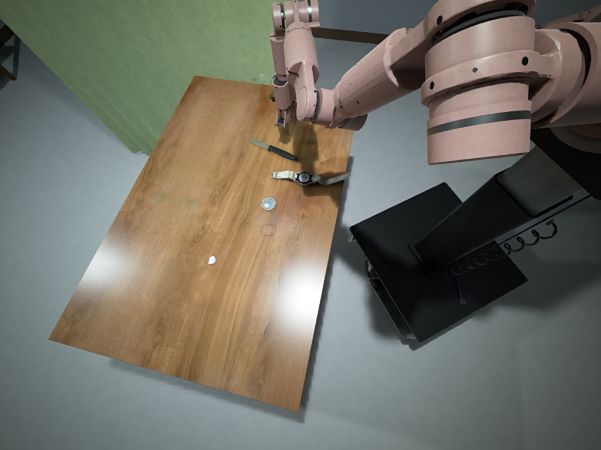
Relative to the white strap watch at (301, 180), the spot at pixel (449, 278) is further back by 0.29 m.
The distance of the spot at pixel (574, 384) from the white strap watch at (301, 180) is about 1.63 m.
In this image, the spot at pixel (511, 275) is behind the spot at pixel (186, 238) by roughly 0.33 m.
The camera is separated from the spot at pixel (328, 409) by 1.23 m.
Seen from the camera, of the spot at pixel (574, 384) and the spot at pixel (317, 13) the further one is the spot at pixel (574, 384).
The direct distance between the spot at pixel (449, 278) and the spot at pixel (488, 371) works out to 0.56 m.
